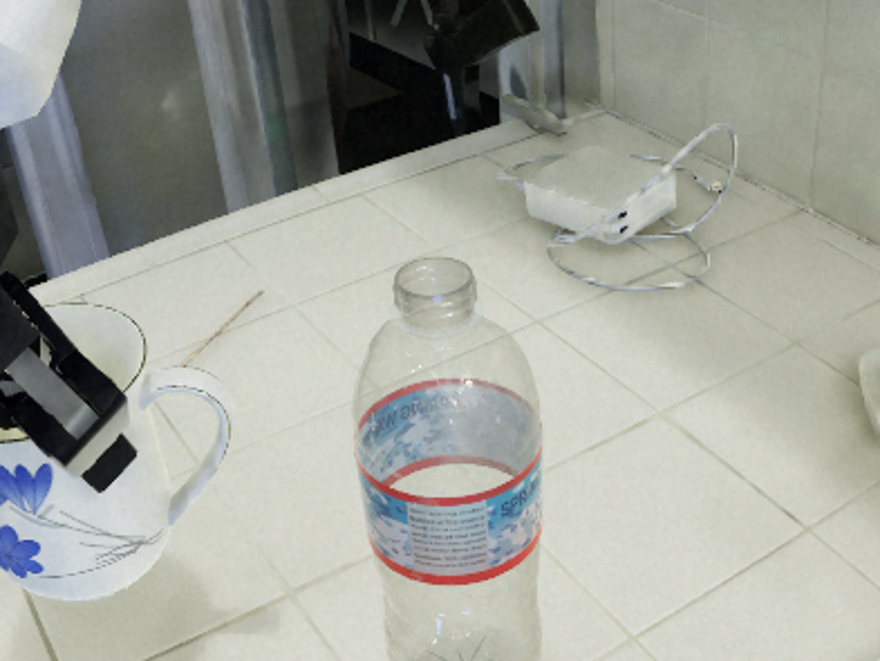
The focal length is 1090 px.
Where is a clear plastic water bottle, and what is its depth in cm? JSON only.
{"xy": [471, 478], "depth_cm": 33.5}
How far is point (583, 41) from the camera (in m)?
0.879
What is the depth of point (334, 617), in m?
0.485
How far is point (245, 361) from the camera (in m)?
0.651
